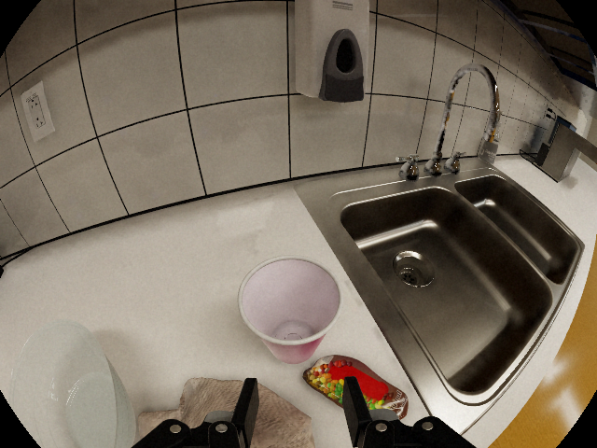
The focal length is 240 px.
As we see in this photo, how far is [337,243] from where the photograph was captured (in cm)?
39.2

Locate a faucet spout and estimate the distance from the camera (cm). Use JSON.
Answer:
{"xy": [451, 90], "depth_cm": 42.9}

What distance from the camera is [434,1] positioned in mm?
329

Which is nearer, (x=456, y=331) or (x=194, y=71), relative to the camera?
(x=194, y=71)

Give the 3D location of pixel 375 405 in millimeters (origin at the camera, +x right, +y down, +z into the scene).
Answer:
(82, 193, 189)

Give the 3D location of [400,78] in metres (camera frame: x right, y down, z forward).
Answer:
(0.251, -0.356, 0.463)

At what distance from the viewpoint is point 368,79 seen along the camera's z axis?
17.59 inches

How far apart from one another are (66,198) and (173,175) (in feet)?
0.947

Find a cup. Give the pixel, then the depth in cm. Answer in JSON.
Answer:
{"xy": [290, 284], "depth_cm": 24.0}

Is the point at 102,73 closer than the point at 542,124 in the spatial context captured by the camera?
Yes

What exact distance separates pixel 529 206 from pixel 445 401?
2.578 ft

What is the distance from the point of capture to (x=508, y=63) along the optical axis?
493 mm

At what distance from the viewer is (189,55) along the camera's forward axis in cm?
30.9

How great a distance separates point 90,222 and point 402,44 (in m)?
0.863

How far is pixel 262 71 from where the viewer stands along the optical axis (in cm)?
37.5

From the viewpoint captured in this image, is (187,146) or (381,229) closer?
(187,146)

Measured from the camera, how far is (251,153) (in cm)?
47.8

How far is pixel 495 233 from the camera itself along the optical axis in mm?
421

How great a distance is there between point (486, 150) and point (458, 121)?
0.222m
